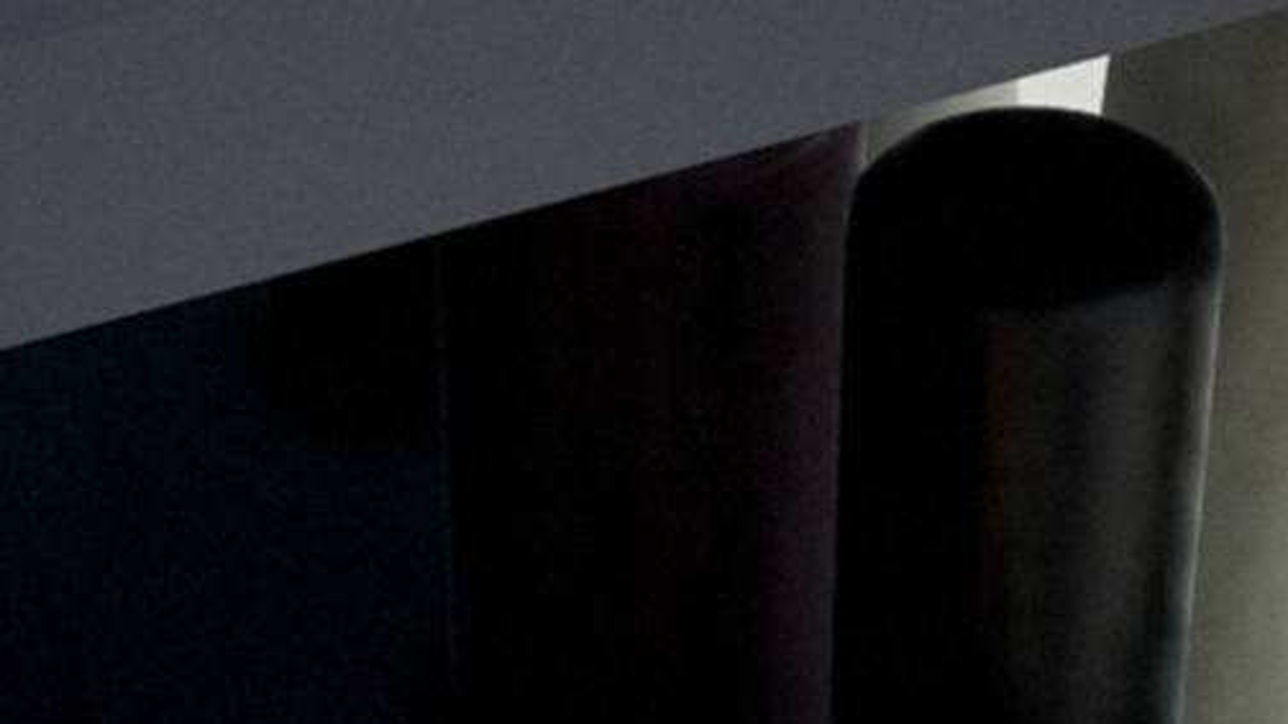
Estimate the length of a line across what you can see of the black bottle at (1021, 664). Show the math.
Actual span ≈ 4.3 cm
Opposite edges: (832, 655), (1185, 672)
Span in pixels = sqrt((1185 - 832)^2 + (672 - 655)^2) = 353 px
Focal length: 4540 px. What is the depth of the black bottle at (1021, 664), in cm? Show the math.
Depth = focal length * actual span / span in pixels = 4540 * 4.3 / 353 = 55.3 cm
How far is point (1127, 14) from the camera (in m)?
0.361
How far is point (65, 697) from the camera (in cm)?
69.2
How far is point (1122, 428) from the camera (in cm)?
52.0
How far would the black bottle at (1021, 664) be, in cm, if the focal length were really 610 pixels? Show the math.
Depth = focal length * actual span / span in pixels = 610 * 4.3 / 353 = 7.4 cm
